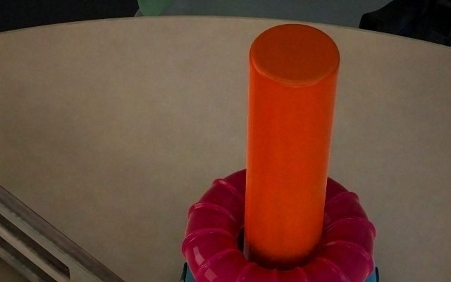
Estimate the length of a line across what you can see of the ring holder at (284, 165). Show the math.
True size: about 3.7 cm
Edges: (247, 143), (329, 151)
Size in the image = sqrt((329 - 247)^2 + (151 - 143)^2) = 82 px
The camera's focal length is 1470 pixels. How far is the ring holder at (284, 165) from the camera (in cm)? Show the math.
Depth = focal length * true size / size in the image = 1470 * 3.7 / 82 = 66.3 cm
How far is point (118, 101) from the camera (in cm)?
88.6
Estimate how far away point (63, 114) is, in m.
0.878
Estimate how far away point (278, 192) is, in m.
0.673
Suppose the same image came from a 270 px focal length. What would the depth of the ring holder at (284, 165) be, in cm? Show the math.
Depth = focal length * true size / size in the image = 270 * 3.7 / 82 = 12.2 cm
